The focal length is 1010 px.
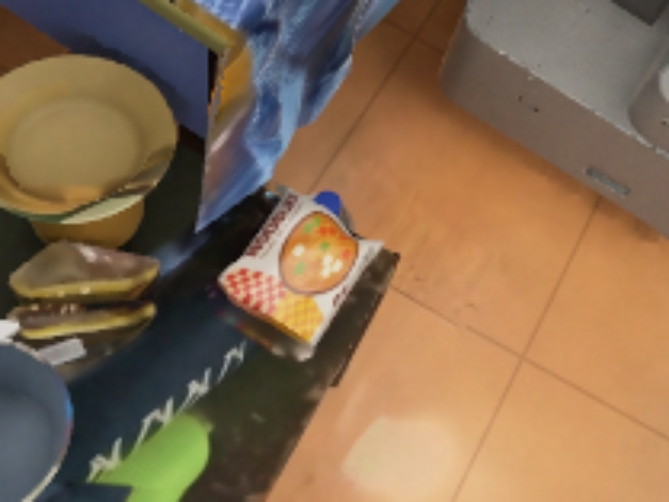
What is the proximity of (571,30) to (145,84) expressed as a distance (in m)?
0.73

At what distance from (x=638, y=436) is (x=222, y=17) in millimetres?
982

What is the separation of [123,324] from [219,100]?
0.777 ft

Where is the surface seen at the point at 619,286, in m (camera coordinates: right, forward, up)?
(0.449, 1.559, -0.058)

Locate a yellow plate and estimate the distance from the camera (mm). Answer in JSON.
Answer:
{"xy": [88, 161], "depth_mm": 904}

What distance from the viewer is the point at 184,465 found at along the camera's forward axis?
37.92 inches

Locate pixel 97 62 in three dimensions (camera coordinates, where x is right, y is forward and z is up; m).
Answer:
(-0.194, 0.912, 0.162)

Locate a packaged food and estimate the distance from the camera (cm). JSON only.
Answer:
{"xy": [56, 330], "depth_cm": 94.0}

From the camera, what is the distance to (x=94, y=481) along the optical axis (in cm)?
95.2

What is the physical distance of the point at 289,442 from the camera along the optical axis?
0.98 m

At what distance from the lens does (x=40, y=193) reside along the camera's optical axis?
34.90 inches

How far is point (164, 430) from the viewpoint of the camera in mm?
972

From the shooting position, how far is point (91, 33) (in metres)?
0.93

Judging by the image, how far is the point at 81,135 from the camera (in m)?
0.91

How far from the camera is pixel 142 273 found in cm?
97.9
